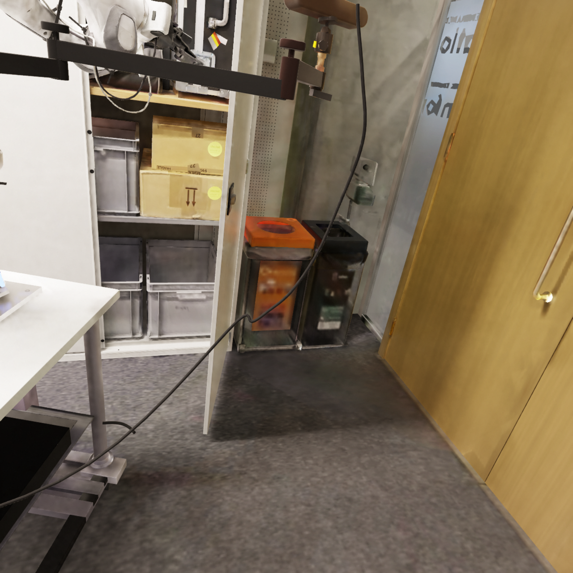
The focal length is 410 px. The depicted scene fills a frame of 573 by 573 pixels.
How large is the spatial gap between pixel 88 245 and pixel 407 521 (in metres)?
1.67

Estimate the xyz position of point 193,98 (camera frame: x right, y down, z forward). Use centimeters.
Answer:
(-39.6, -80.0, 173.9)

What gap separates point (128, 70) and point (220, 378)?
1665 mm

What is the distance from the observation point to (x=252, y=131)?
173.8 centimetres

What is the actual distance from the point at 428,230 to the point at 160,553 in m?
1.72

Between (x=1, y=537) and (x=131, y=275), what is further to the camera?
(x=131, y=275)

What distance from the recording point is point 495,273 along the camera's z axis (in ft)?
5.36

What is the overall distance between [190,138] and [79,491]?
55.17 inches

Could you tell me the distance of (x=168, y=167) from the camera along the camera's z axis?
1.79 metres

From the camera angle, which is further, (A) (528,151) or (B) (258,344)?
(B) (258,344)

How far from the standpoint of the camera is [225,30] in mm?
1647

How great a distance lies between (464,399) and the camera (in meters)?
1.80

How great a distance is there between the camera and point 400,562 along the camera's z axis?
135.7 centimetres

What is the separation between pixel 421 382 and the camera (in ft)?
6.82

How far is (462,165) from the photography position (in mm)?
1796

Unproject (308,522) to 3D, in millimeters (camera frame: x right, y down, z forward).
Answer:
(78, 826, 1432)

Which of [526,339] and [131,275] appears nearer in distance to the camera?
[526,339]
